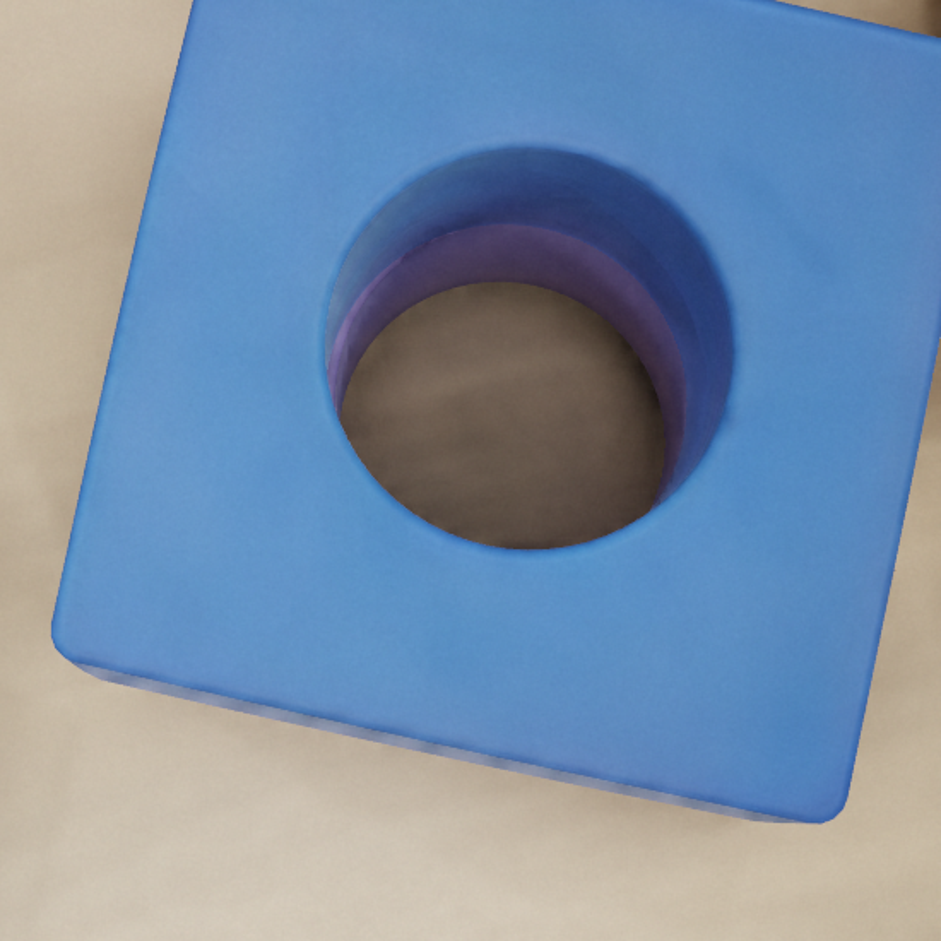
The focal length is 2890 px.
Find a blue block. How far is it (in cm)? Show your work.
Pixel: (284, 223)
Edge pixels: (126, 280), (920, 442)
Apparent size = √((920 − 126)² + (442 − 280)²) = 810 px
Real size ≈ 7.5 cm
Distance = focal length × real size ÷ apparent size = 2890 × 7.5 ÷ 810 = 26.8 cm
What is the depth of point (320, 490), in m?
0.268
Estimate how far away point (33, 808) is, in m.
0.341
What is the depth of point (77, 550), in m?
0.268
